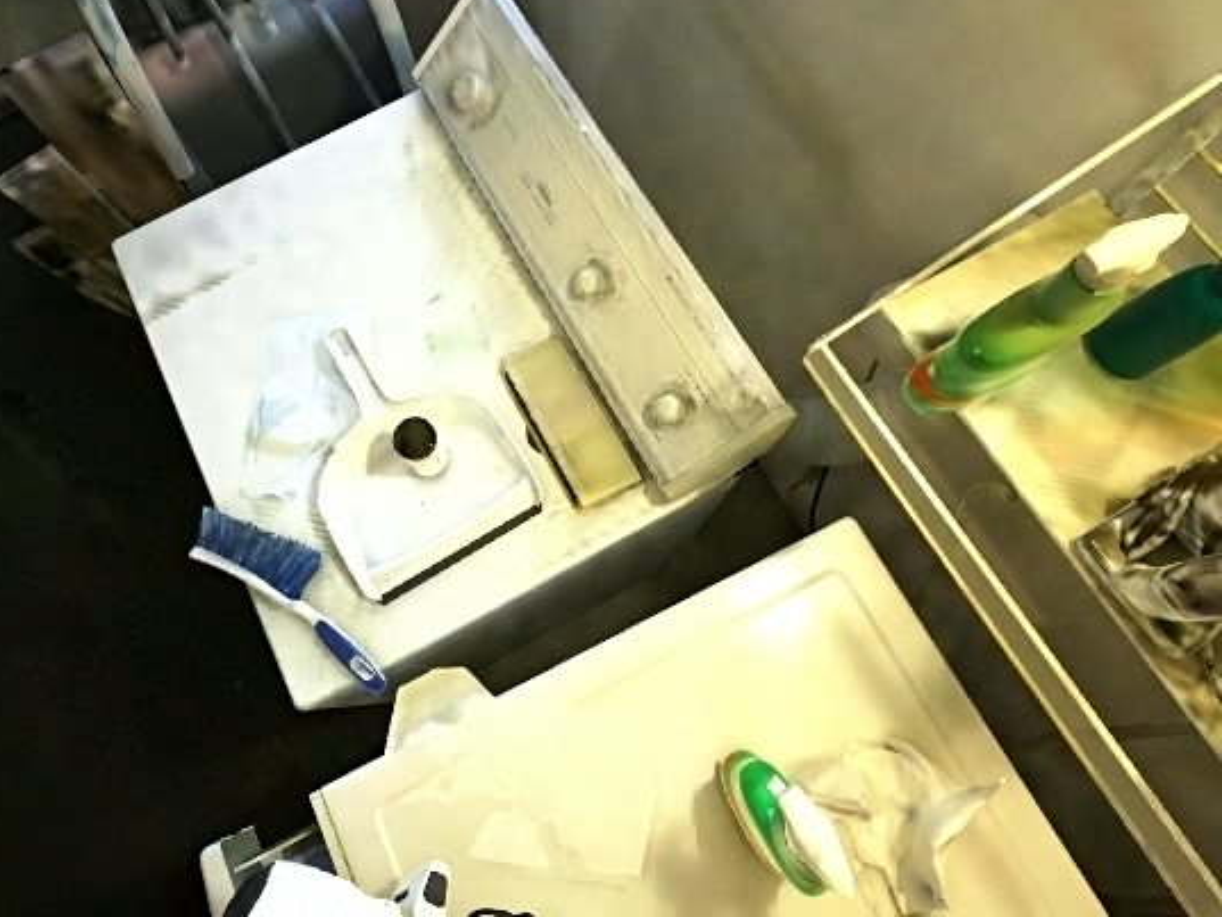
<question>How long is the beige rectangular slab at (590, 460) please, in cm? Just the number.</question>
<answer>21.8</answer>
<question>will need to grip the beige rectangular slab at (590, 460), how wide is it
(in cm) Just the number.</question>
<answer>8.6</answer>
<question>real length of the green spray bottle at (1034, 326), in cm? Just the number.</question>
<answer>23.8</answer>
